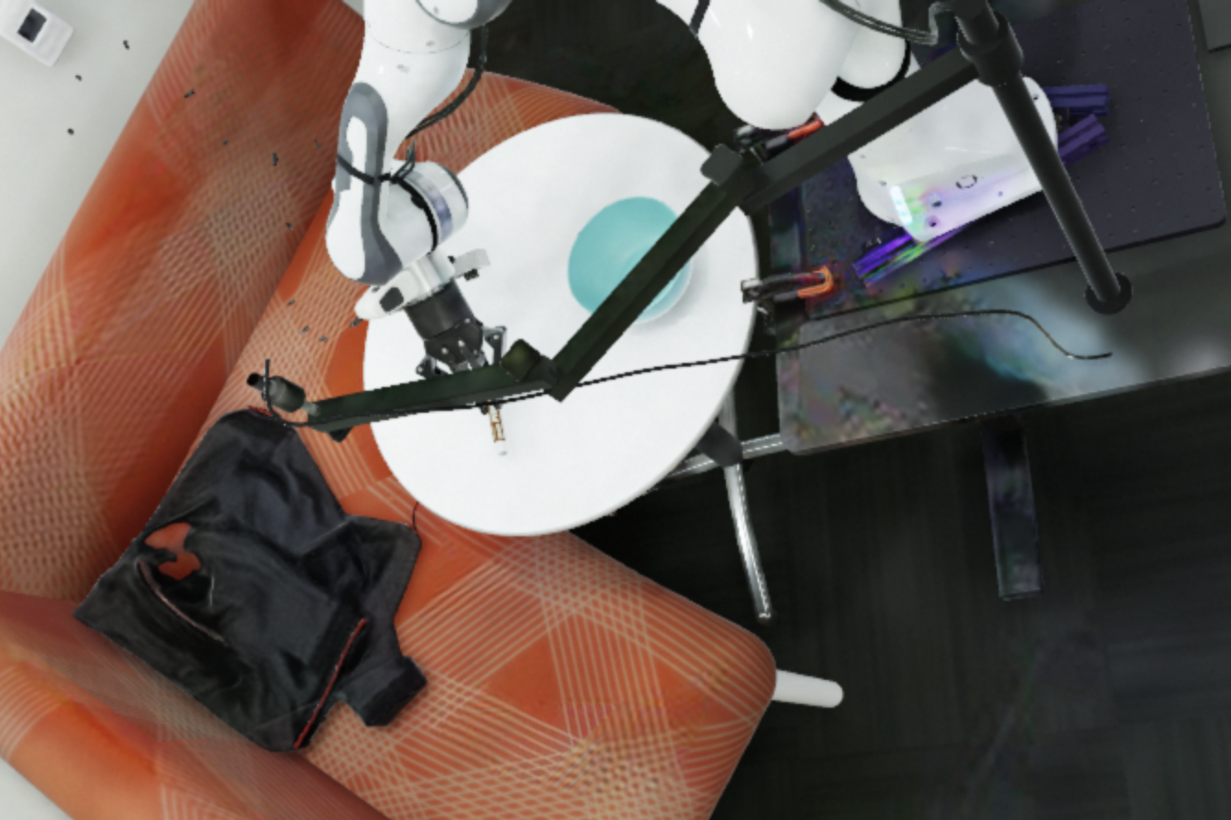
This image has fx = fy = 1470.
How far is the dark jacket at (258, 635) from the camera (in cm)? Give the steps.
Real span ≈ 36.6 cm
Edges: (206, 709), (345, 512)
Span in the image = √((345 - 206)² + (709 - 512)²) = 241 px
Depth = focal length × real span / span in the image = 1470 × 36.6 / 241 = 223.2 cm
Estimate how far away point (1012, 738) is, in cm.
221.2
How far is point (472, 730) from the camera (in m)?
2.129
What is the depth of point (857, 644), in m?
2.369
